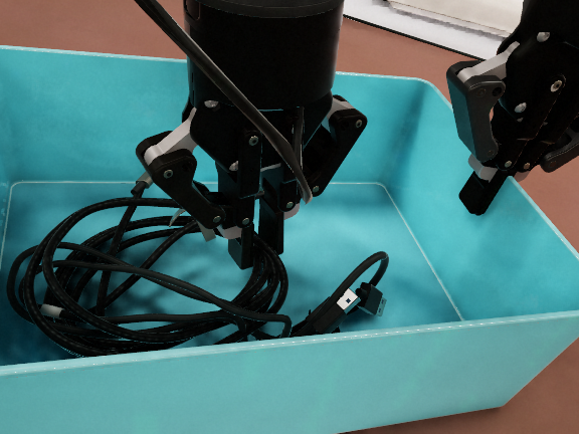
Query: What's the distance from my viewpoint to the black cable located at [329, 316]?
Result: 33.0 centimeters
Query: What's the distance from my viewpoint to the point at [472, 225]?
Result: 39.4 centimeters
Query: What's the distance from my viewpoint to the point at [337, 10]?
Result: 25.8 centimeters
